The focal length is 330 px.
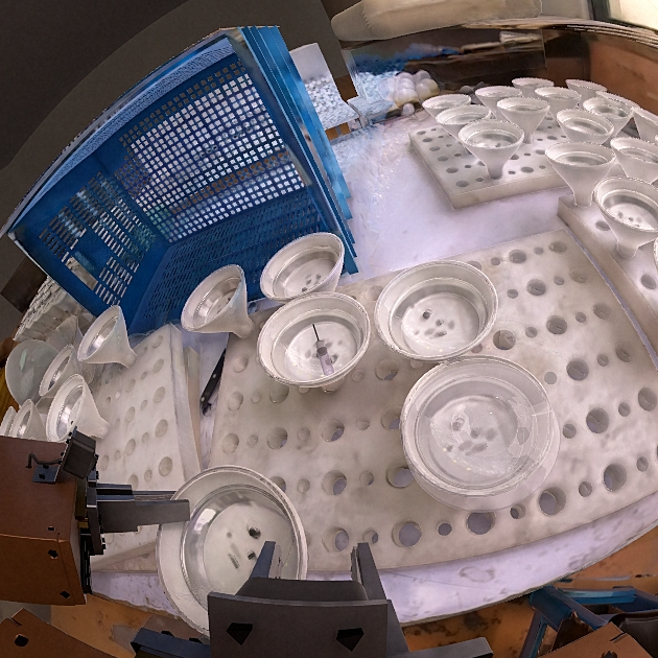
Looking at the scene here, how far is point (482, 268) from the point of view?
403 mm

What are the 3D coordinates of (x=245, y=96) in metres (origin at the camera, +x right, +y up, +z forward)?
(-0.182, 0.510, 0.575)

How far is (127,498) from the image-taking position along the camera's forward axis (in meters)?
0.165

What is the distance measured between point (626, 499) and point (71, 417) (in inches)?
28.74

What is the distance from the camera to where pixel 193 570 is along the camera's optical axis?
0.177 metres

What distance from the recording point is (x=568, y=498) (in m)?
0.211

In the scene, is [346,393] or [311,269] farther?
[311,269]

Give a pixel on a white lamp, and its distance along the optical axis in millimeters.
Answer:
(452, 119), 570 millimeters

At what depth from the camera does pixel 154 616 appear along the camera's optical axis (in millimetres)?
893

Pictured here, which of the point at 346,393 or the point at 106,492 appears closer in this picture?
the point at 106,492

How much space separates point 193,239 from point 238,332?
52.8 centimetres

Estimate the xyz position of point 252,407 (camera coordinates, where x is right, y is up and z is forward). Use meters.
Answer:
(-0.100, -0.103, 0.410)

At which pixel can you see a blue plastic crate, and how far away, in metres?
[190, 262], 0.777 metres

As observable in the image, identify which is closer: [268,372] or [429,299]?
[268,372]

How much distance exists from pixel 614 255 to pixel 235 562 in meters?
0.549

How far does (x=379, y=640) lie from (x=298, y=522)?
0.467ft

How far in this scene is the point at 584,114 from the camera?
40.8 cm

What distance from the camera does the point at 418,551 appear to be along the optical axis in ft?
0.791

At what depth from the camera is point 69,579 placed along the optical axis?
0.086 m
